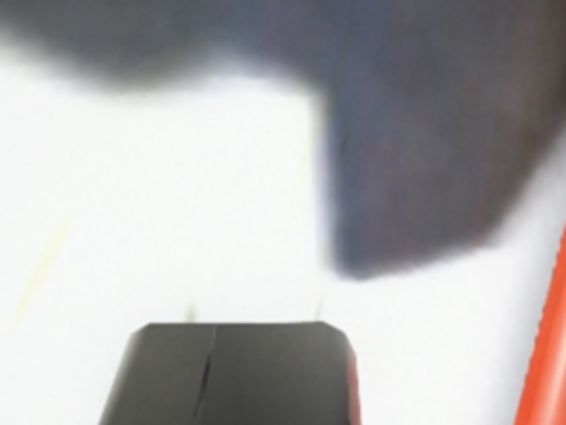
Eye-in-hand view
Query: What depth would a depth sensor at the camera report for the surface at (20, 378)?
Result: 11.4 centimeters.
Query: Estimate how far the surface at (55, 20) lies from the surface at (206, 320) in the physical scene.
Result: 2.2 centimeters.
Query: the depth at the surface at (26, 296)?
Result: 11.2 centimeters.
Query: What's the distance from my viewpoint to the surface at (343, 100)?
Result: 11.3 centimeters.
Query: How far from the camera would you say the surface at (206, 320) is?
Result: 11.6 centimeters.
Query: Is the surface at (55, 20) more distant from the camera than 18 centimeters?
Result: No.
